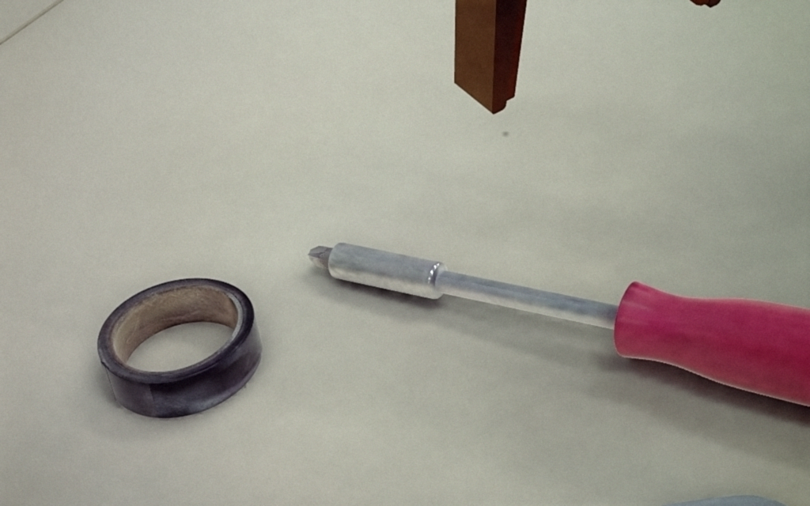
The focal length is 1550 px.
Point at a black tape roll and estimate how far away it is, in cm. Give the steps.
Location: (231, 377)
Opposite edges: (104, 372), (257, 323)
Size in the image = sqrt((257 - 104)^2 + (372 - 323)^2) = 161 px
True size: about 4.1 cm
Depth = focal length * true size / size in the image = 1550 * 4.1 / 161 = 39.5 cm
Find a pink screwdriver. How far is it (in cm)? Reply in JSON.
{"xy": [758, 348], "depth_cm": 35.9}
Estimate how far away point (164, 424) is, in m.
0.394
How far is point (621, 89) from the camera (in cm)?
49.6
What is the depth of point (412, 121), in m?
0.497
